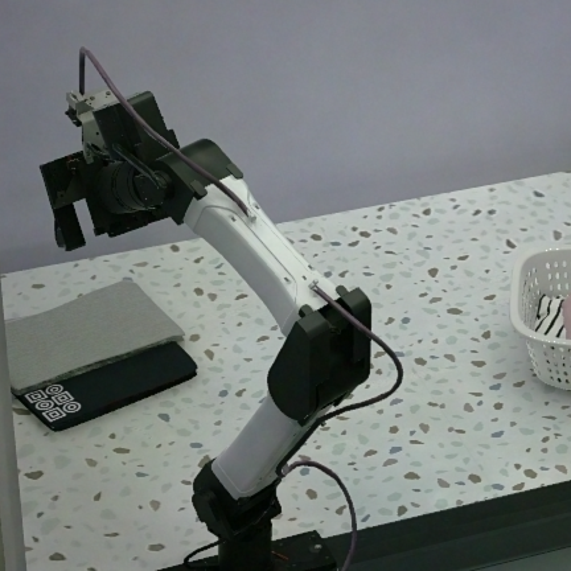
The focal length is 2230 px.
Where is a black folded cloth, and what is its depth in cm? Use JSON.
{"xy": [66, 411], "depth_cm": 282.9}
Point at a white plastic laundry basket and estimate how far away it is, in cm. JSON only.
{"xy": [549, 255], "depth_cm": 302.6}
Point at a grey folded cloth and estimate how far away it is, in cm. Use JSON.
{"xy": [106, 321], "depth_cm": 297.4}
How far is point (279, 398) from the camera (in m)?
2.31
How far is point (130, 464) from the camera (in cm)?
276.9
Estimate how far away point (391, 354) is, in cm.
226.9
